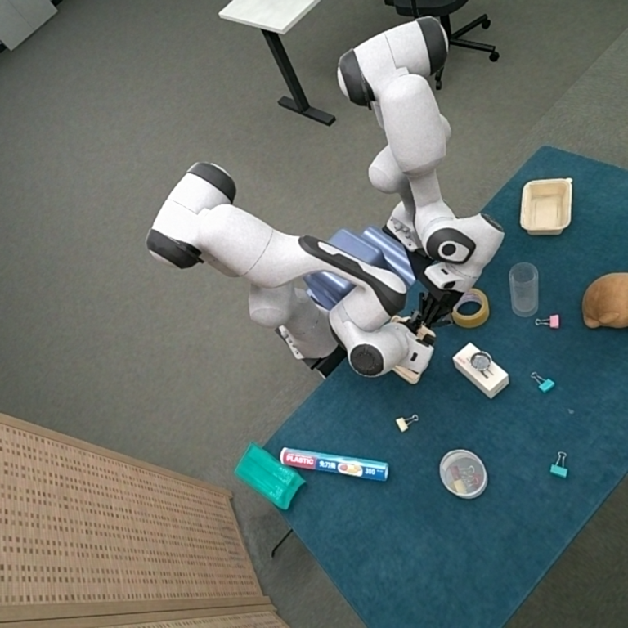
From the camera's viewpoint, the closer of the beige tray at (x=545, y=201) and the clear cylindrical container at (x=527, y=276) is the clear cylindrical container.
Of the white box at (x=494, y=375) and point (x=232, y=515), nearest the camera position is the white box at (x=494, y=375).
Depth-wise, of point (x=203, y=513) and the blue cylinder at (x=376, y=472), the nearer is the blue cylinder at (x=376, y=472).
The camera is separated from point (x=269, y=468) by 126 cm.
From the viewpoint of this photo, point (x=396, y=101) is 86 cm away.
Going straight from the white box at (x=494, y=375) to the clear cylindrical container at (x=527, y=276) covers 27 cm.
Looking through the camera, point (x=167, y=252) is about 86 cm away.
